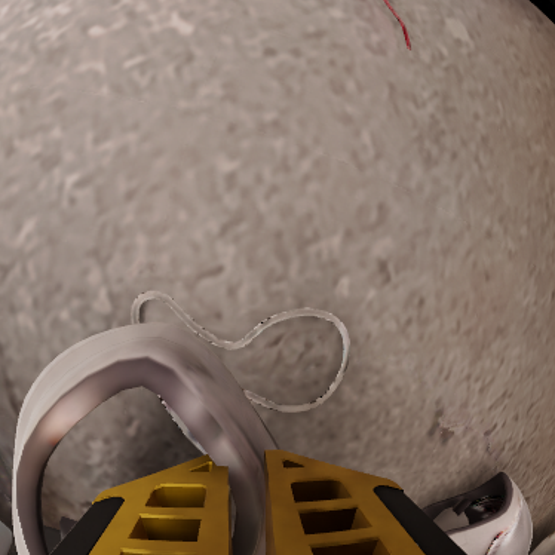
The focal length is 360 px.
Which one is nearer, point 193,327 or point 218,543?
point 218,543

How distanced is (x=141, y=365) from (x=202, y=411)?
0.017 meters

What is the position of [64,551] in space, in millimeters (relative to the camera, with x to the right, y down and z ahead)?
(-29, 38, 34)

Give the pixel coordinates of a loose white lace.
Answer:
(296,408)

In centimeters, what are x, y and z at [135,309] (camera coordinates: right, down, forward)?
(-8.4, 1.8, 20.5)

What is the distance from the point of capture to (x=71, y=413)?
0.211ft

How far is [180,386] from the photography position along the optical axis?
0.075m

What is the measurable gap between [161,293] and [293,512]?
18.2 centimetres

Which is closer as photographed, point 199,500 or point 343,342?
point 199,500

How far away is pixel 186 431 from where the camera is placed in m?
0.215

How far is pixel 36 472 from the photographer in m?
0.061

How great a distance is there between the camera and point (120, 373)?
0.071 m

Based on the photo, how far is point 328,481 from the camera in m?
0.065

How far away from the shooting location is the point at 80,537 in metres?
0.038

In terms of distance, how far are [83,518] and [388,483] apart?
0.186 feet

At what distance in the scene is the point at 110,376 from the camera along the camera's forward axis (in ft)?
0.230

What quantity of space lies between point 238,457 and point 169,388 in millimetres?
22

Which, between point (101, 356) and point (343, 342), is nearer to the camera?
point (101, 356)
